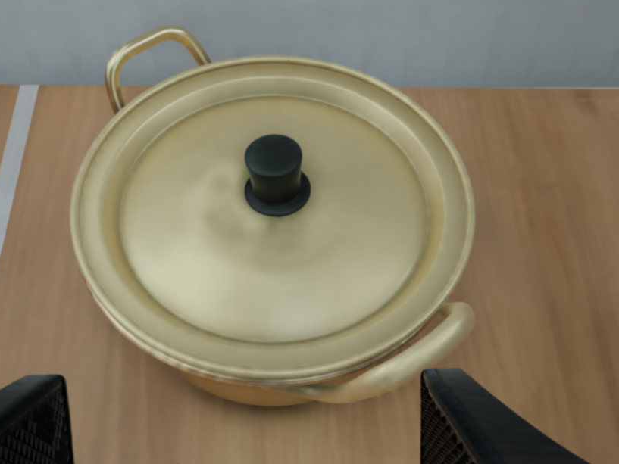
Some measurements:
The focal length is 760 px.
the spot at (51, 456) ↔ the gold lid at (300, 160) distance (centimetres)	20.2
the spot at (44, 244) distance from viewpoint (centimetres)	39.2
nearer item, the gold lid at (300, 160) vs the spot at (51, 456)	spot at (51, 456)
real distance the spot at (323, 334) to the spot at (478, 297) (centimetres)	12.0
